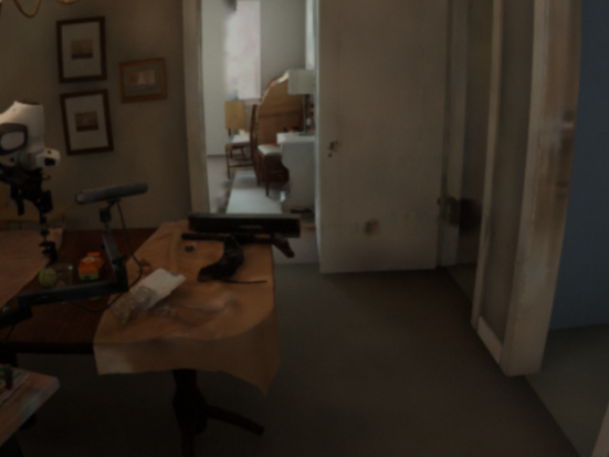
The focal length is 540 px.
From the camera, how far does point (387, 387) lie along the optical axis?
2424 millimetres

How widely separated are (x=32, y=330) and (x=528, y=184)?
1.963 meters

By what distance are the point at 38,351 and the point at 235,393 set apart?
1108 mm

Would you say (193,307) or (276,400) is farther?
(276,400)

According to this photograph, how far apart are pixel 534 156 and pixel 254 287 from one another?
4.184ft

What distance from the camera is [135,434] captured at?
2.107m

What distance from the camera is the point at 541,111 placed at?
204.0 centimetres

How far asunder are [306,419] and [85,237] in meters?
1.224

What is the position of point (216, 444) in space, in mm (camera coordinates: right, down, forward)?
(-363, 870, 2067)

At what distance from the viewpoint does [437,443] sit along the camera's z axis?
6.675 ft

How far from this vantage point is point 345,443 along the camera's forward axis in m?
2.068

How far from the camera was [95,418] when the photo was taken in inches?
86.19

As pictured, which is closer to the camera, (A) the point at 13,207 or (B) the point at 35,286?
(B) the point at 35,286

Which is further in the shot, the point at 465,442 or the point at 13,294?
the point at 465,442

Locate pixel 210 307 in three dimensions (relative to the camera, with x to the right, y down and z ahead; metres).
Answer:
(-0.280, 0.233, 1.596)

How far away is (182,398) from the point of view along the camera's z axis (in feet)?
6.535

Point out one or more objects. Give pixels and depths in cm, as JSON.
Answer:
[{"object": "black fabric bag", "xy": [213, 270], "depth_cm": 173.6}, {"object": "long dark box", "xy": [247, 221], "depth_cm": 218.6}]

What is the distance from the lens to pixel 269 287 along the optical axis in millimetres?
1723
